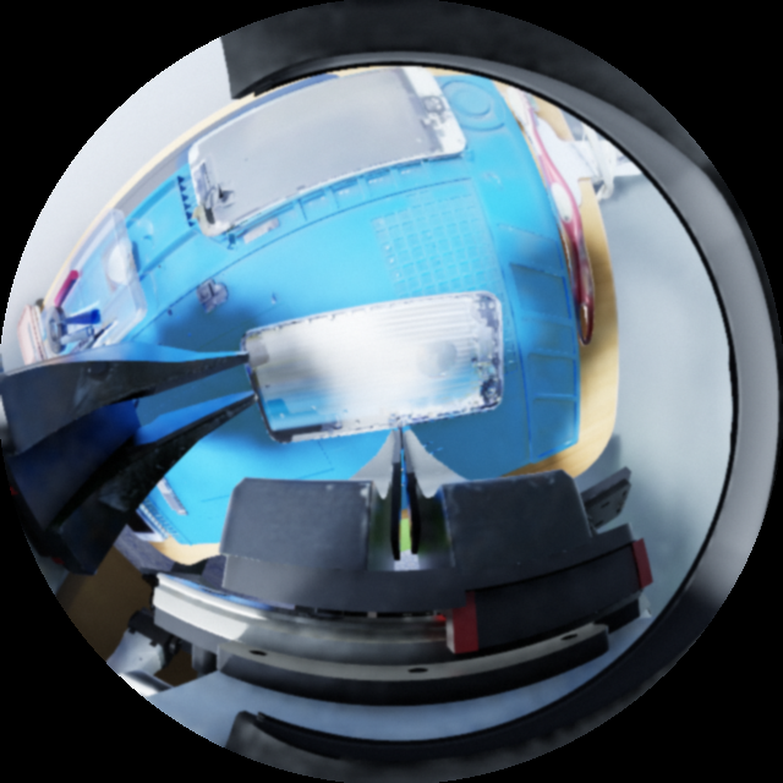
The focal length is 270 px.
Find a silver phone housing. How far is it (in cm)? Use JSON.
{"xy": [376, 361], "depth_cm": 15.8}
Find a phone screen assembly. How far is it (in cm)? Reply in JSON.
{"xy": [264, 144], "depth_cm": 9.2}
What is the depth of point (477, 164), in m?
0.114
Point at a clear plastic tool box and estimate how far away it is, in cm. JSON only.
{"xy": [111, 305], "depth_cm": 11.6}
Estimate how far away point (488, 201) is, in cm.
12.4
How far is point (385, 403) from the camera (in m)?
0.169
